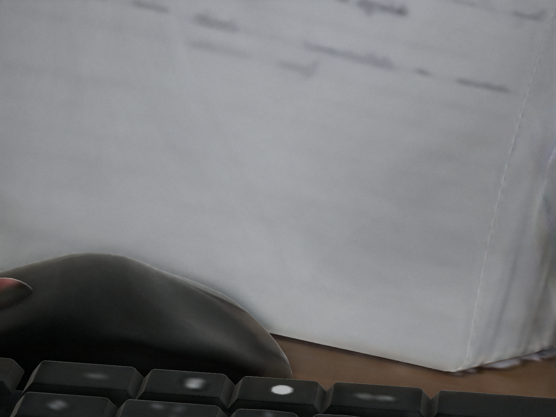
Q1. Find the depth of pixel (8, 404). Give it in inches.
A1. 21.2

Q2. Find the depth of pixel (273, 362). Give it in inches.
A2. 22.8

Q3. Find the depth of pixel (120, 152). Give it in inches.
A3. 25.0

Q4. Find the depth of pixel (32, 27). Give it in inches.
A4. 25.4

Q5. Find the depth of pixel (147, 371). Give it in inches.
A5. 21.8

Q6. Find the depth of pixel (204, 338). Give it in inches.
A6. 22.4

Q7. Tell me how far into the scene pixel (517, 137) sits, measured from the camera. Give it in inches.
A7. 24.1

